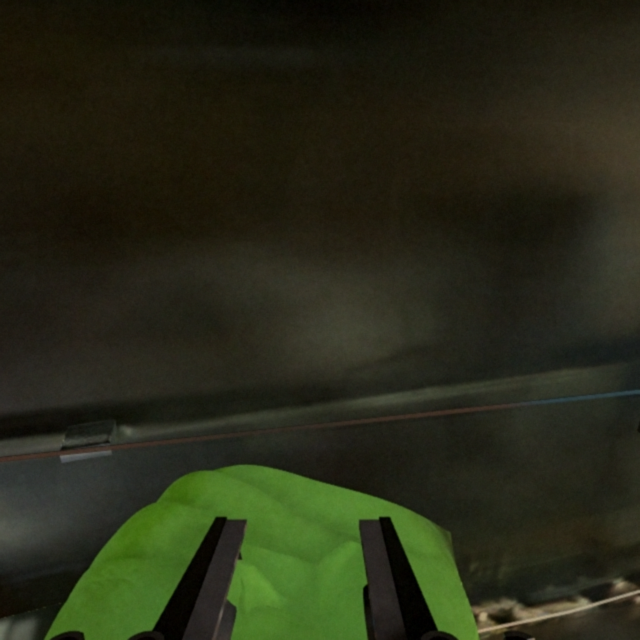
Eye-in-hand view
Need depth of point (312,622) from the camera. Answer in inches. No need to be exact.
around 6in
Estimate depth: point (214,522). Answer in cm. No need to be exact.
around 18cm
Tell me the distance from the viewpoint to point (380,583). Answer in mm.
around 146mm
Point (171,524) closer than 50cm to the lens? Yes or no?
yes
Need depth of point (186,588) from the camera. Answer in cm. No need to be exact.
around 14cm
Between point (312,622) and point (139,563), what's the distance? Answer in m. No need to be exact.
around 0.07m
